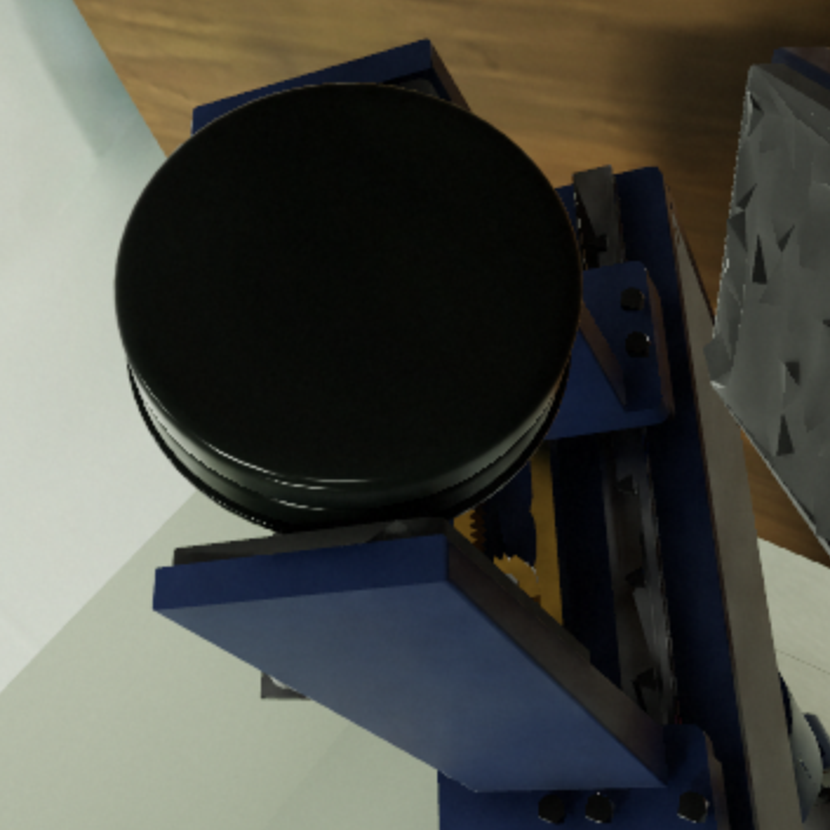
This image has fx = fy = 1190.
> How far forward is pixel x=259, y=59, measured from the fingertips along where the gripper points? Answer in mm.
The gripper's remaining advance to be level with pixel x=259, y=59 is 313 mm.
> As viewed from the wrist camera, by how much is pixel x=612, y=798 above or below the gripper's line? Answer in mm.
In the end effector frame, the vertical misalignment between the approach axis and pixel x=612, y=798 is 92 mm down.
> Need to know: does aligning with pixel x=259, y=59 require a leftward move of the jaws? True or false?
true
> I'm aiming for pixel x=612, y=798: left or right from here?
In the photo, pixel x=612, y=798 is found to the right of the gripper.
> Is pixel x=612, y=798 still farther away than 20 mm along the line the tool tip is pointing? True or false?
true
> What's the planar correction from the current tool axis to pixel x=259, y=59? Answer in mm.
The alignment correction needed for pixel x=259, y=59 in gripper coordinates is 13 mm left and 51 mm down.
